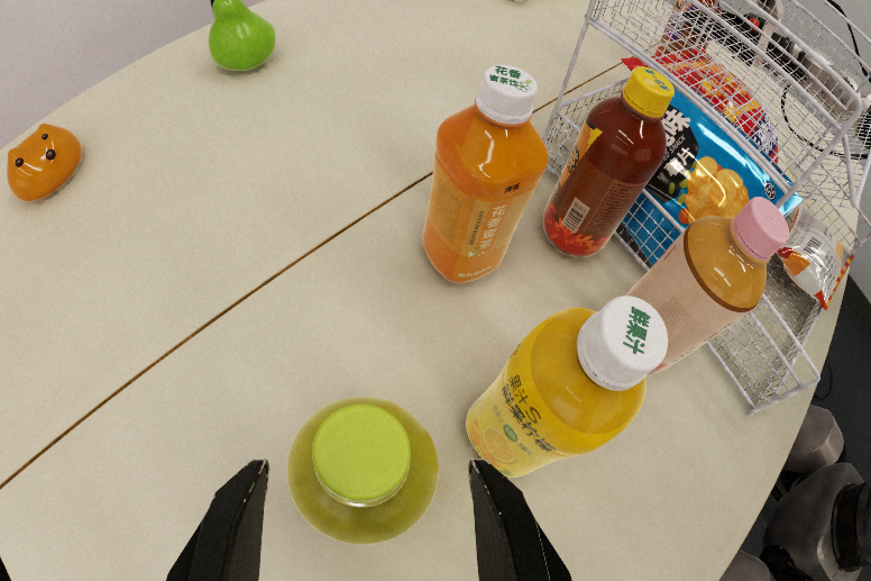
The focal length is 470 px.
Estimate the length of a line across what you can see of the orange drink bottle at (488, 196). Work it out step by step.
Physical span ~ 5.9 cm
Opposite edges: (432, 181), (525, 207)
Apparent span = sqrt((525 - 432)**2 + (207 - 181)**2) = 97 px
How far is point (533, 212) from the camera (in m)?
0.372
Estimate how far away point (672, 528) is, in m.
0.258
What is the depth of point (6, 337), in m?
0.323
